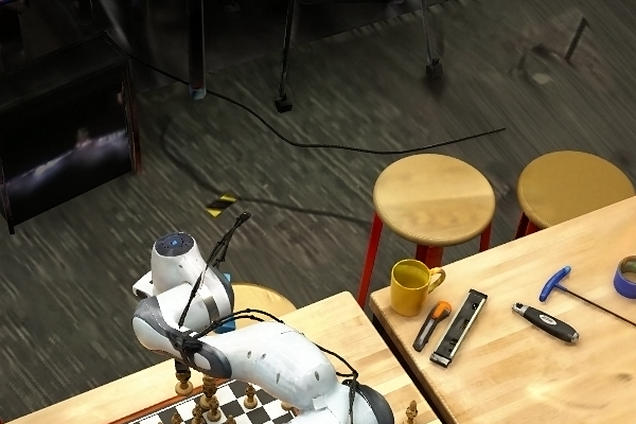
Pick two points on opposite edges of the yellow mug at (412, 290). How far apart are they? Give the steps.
Physical size ≈ 12.5 cm
Endpoints: (404, 316), (422, 262)
Apparent size = √((422 - 404)² + (316 - 262)²) = 57 px
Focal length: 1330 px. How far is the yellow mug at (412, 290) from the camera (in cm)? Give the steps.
Distance = focal length × physical size / apparent size = 1330 × 12.5 / 57 = 291.7 cm
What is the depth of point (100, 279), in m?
4.203
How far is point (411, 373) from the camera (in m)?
2.943
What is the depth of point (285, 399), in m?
2.103
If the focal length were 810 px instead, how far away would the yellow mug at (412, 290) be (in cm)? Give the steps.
Distance = focal length × physical size / apparent size = 810 × 12.5 / 57 = 177.6 cm
